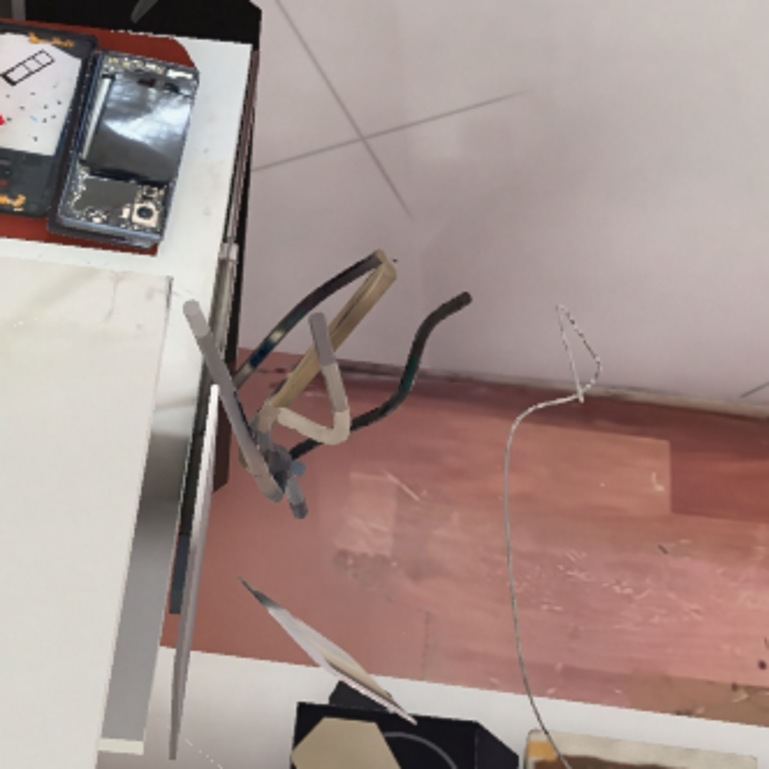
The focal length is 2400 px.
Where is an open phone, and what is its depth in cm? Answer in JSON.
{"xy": [130, 165], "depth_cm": 167.8}
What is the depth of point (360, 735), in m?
1.68
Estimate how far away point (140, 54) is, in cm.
176.7
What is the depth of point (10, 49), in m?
1.76
